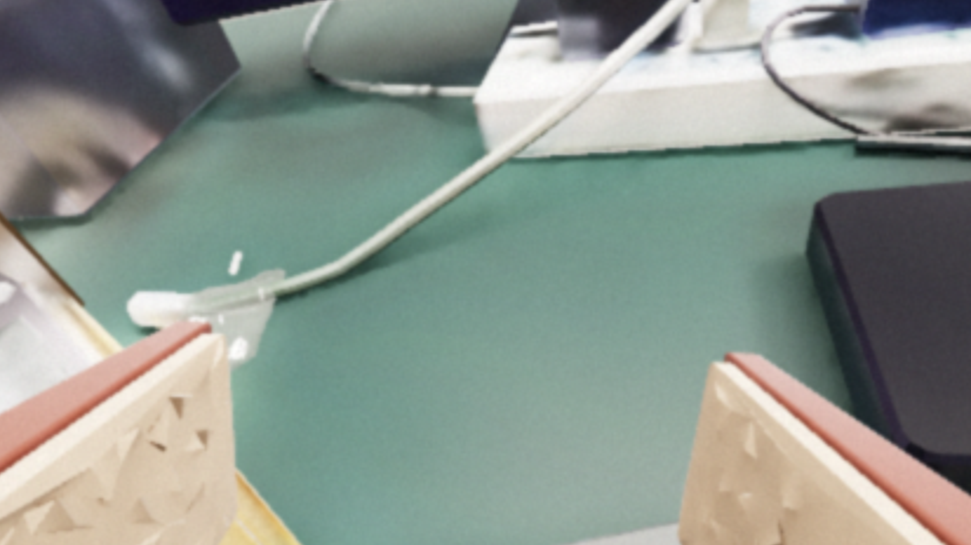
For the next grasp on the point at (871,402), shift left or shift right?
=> right
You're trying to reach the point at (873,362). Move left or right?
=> right
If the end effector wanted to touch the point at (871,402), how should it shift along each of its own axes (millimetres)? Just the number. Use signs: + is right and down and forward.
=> 106, 34, 85
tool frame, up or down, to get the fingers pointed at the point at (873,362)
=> down
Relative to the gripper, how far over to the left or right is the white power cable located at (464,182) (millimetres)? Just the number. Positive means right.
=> -4
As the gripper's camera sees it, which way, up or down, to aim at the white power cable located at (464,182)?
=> up
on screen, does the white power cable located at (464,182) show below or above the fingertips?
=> above
